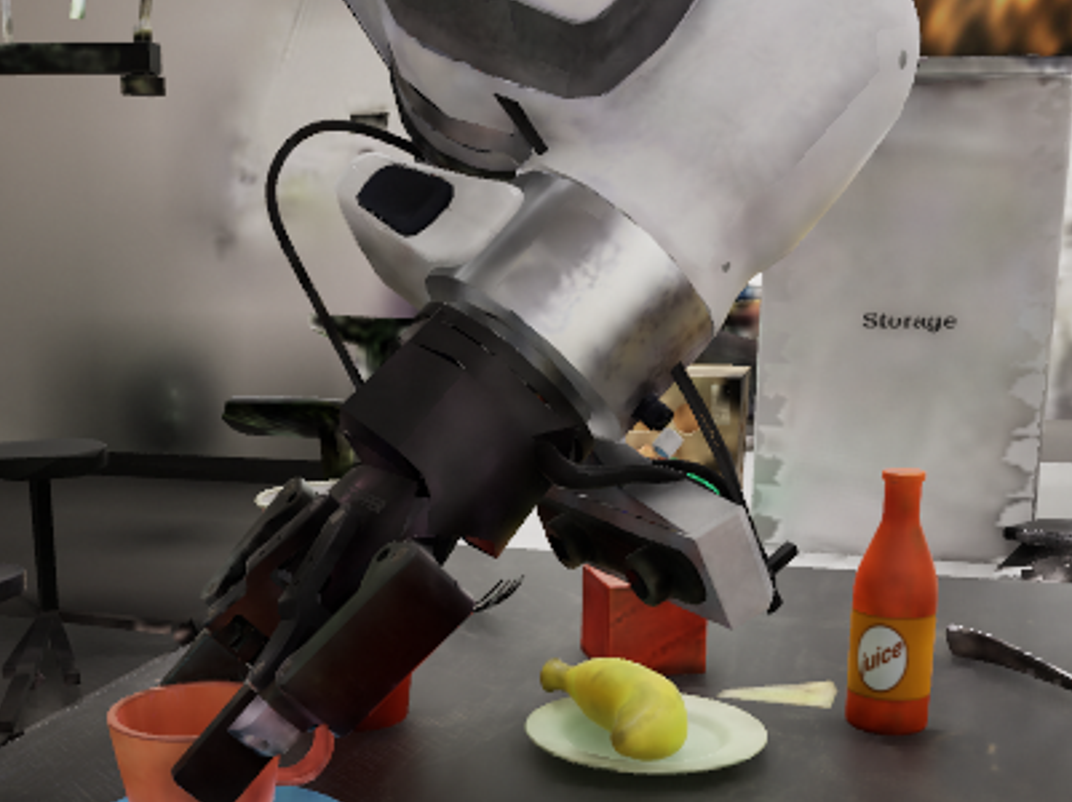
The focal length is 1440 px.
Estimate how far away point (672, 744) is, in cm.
55.2
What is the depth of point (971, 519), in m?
1.315
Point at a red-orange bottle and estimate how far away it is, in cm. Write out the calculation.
Pixel: (875, 688)
Edges: (884, 734), (900, 524)
Apparent size = sqrt((900 - 884)**2 + (734 - 524)**2) = 211 px
Actual size ~ 8.7 cm
Distance from the camera = focal length * actual size / apparent size = 1440 * 8.7 / 211 = 59.4 cm
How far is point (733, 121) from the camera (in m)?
0.446
